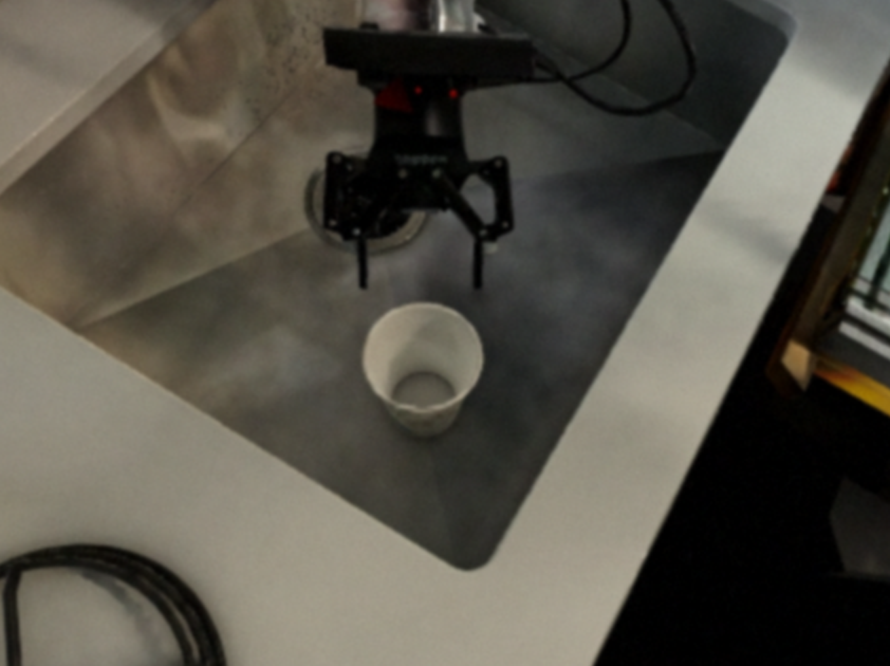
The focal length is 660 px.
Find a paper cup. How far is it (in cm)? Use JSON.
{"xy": [411, 364], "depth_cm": 58.0}
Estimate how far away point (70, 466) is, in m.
0.379
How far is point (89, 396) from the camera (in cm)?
39.3
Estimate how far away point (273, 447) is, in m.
0.563
